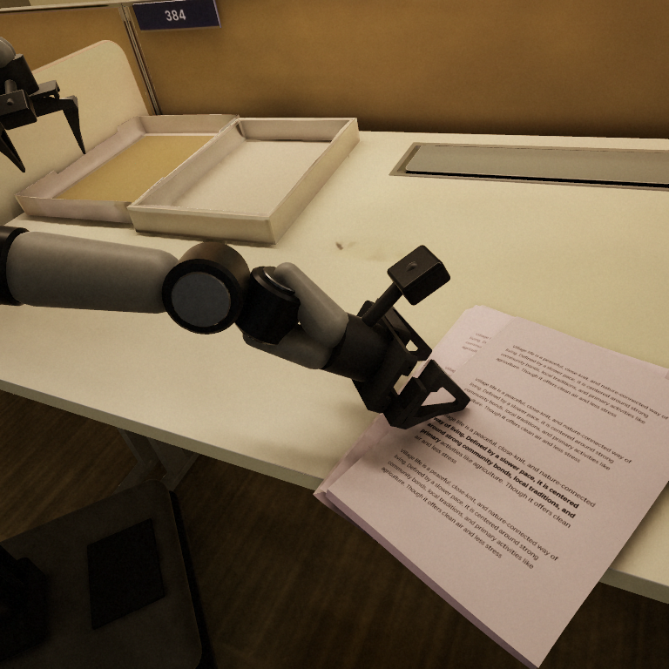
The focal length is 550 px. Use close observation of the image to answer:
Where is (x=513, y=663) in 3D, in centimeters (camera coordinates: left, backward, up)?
(-36.7, -112.7, -67.4)

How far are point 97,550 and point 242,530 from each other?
36.3cm

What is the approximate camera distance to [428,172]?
97.6 centimetres

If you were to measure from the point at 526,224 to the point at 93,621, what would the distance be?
1.103 meters

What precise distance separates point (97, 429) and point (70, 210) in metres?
0.995

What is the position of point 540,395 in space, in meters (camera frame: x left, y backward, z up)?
(-0.199, -0.530, -0.059)

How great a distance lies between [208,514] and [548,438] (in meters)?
1.206

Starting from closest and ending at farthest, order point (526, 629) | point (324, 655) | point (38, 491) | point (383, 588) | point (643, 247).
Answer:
point (526, 629)
point (643, 247)
point (324, 655)
point (383, 588)
point (38, 491)

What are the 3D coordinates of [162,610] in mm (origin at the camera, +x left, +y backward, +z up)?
(346, -1108, -555)

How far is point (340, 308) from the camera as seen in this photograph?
0.479m

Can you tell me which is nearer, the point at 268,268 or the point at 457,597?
the point at 457,597

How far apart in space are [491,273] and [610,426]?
0.282 meters

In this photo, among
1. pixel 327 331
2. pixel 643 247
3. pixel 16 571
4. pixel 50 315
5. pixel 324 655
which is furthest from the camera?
pixel 324 655

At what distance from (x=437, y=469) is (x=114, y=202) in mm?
757

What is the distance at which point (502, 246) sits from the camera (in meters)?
0.765

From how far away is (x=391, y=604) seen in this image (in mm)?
1249

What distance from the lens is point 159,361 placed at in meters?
0.686

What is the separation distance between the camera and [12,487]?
65.86 inches

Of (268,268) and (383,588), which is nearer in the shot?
(268,268)

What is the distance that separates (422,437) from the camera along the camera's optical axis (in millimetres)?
519

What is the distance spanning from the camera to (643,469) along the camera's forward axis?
18.12 inches

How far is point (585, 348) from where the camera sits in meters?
0.567

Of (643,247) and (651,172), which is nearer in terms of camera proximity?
(643,247)
